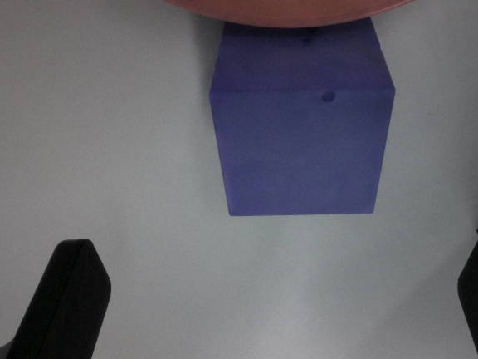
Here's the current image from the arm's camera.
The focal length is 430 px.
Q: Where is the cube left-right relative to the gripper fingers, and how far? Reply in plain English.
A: Laterally, the cube lies away from the gripper tips by 1.5 centimeters to the right.
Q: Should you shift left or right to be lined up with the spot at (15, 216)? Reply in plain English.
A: Relative to the end effector, the spot at (15, 216) falls on the left.
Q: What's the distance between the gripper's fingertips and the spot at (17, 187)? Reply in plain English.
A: From the end effector fingertips to the spot at (17, 187) it is 20.3 centimeters.
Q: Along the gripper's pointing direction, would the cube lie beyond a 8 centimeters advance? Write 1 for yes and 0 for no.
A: 0
